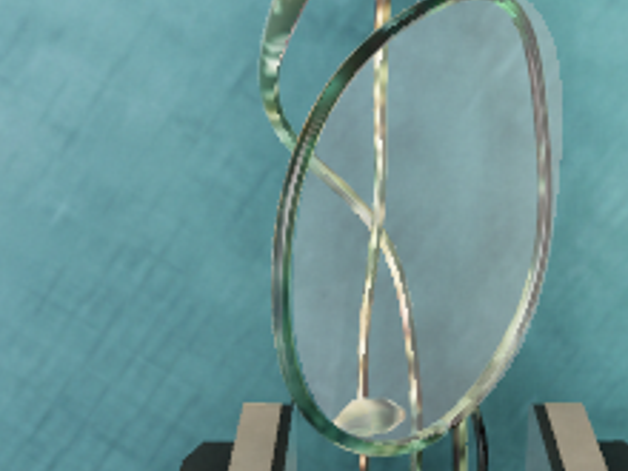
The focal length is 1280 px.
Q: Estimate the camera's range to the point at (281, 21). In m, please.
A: 0.13 m.
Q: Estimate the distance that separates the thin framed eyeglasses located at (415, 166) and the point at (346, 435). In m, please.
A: 0.03 m.
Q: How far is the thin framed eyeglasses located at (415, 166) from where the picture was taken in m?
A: 0.14 m.
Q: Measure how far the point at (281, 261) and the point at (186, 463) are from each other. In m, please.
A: 0.04 m.
